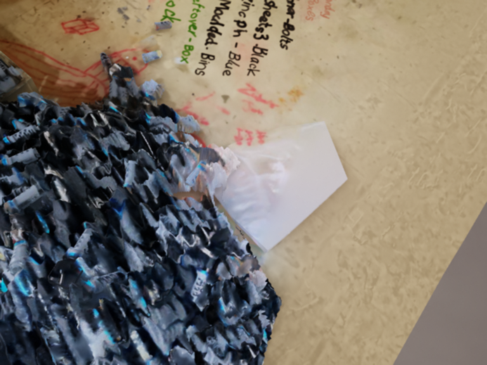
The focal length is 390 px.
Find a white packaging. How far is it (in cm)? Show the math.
Position in the image: (291, 189)
Opposite edges: (249, 137), (314, 210)
Span in pixels = √((314 - 249)² + (210 - 137)²) = 98 px
Actual span ≈ 12.9 cm
Distance from the camera = focal length × actual span / span in pixels = 390 × 12.9 / 98 = 51.3 cm
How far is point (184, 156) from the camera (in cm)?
45.5
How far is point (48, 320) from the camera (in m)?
0.34
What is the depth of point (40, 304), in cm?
33.0
